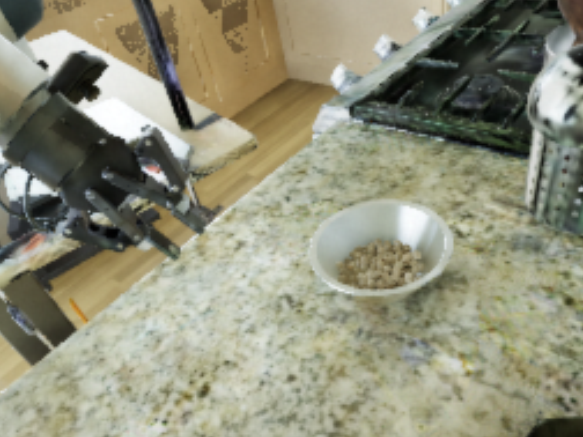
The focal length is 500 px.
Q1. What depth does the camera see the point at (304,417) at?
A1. 16.1 inches.

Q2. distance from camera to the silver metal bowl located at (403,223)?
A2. 21.0 inches.

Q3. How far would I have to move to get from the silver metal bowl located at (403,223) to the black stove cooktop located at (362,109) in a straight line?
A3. 11.6 inches.

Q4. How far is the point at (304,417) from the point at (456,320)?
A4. 6.6 inches.

